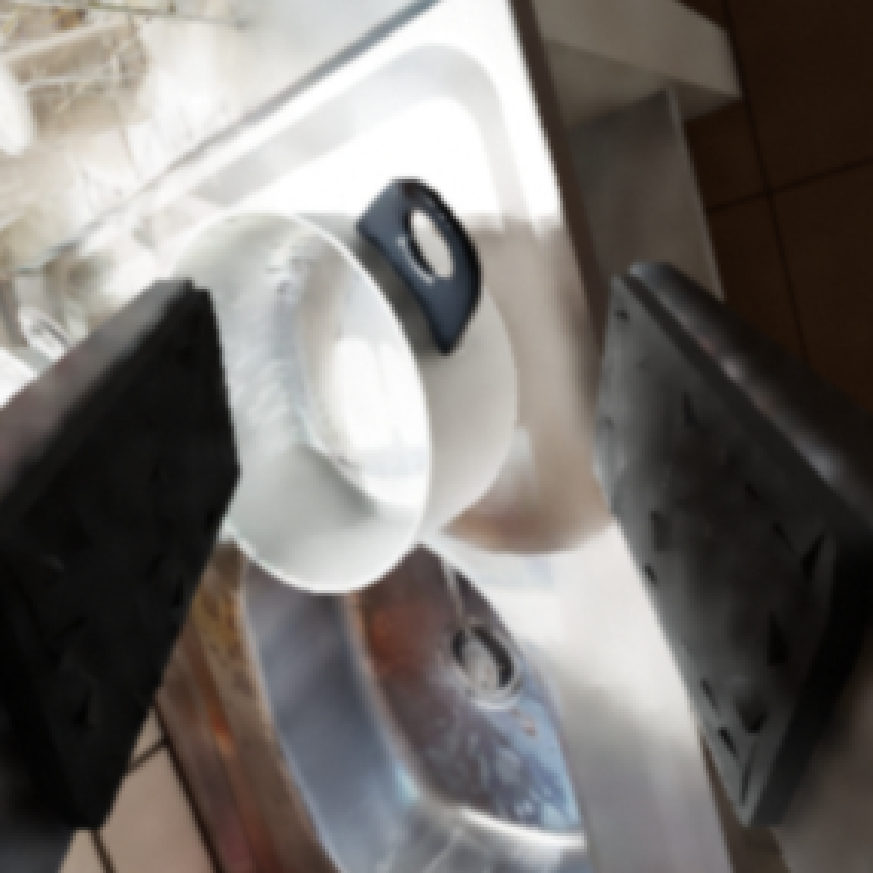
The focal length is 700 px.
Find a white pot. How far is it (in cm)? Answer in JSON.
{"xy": [375, 330], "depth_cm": 48.6}
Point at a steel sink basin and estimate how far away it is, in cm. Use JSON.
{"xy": [460, 862], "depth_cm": 73.3}
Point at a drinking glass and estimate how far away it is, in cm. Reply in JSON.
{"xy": [16, 101], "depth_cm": 37.8}
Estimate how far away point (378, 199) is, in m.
0.334
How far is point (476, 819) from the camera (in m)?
0.766
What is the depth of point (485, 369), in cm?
37.8
